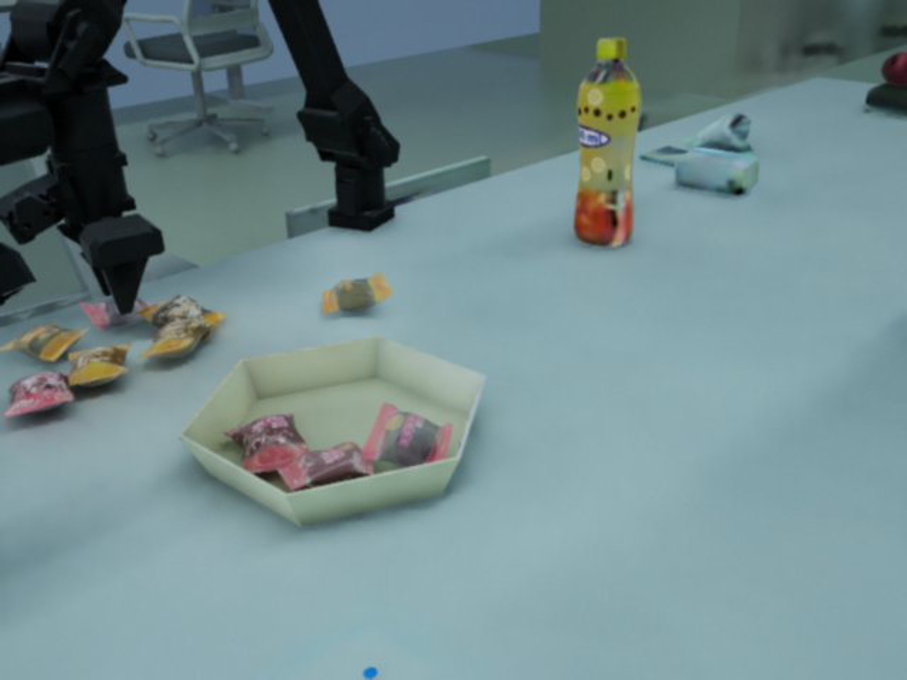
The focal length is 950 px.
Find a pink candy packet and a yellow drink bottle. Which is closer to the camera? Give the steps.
Pink candy packet: pixel (350, 456), depth ≈ 63.5 cm
Yellow drink bottle: pixel (608, 166), depth ≈ 103.5 cm
Compare the depths: 63.5 < 103.5
Closer: pink candy packet
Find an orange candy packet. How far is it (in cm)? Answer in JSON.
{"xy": [31, 344], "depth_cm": 83.9}
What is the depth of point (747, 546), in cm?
59.0
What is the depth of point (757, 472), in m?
0.663
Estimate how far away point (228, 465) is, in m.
0.626
